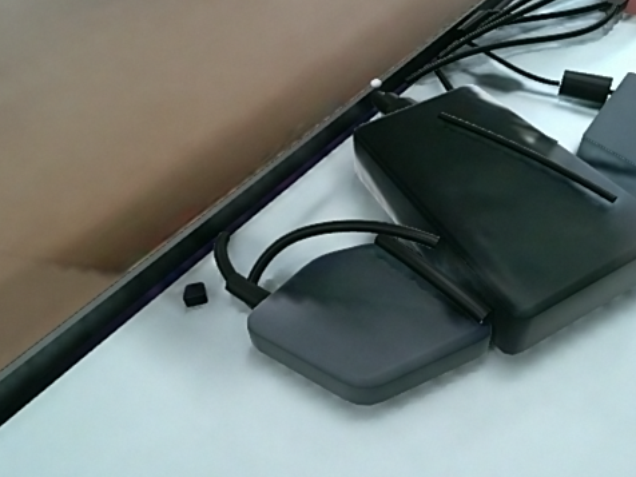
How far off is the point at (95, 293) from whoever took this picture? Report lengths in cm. 27 centimetres
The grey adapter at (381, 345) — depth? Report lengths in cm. 23 centimetres
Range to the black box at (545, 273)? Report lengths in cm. 23 centimetres
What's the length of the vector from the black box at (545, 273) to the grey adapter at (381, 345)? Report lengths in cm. 8 centimetres
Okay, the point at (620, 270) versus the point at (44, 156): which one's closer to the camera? The point at (620, 270)
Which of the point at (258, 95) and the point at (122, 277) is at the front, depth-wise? The point at (122, 277)
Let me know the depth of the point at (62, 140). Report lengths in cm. 37 centimetres
